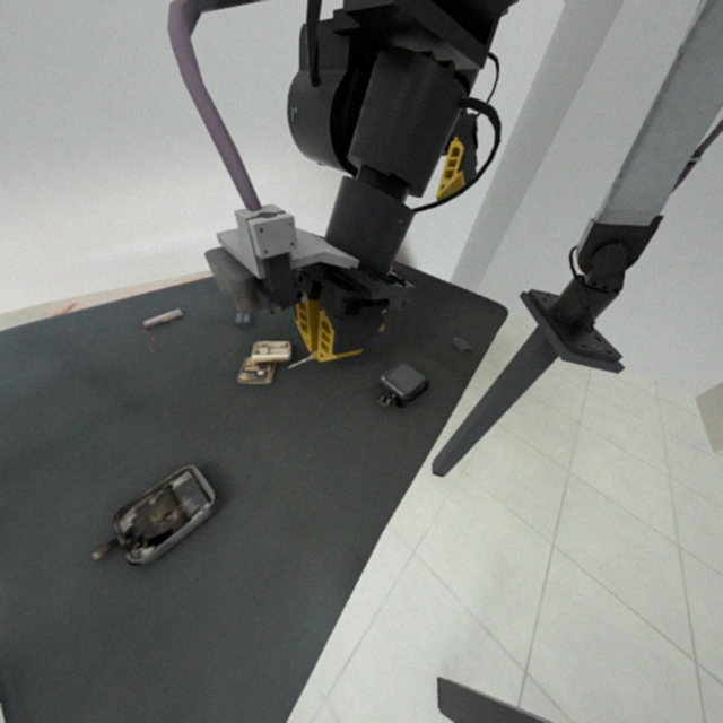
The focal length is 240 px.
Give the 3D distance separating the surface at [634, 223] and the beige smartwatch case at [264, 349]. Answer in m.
Approximately 0.477 meters

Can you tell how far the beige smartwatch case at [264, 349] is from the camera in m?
Approximately 0.270 meters

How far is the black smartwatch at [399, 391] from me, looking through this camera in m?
Approximately 0.232 meters

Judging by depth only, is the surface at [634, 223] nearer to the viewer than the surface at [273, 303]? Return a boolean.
False

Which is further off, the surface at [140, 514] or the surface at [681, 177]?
The surface at [681, 177]

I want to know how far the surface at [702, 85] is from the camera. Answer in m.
Approximately 0.235 meters

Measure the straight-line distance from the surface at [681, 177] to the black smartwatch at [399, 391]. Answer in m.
Approximately 0.427 meters

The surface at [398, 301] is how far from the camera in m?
Approximately 0.176 meters

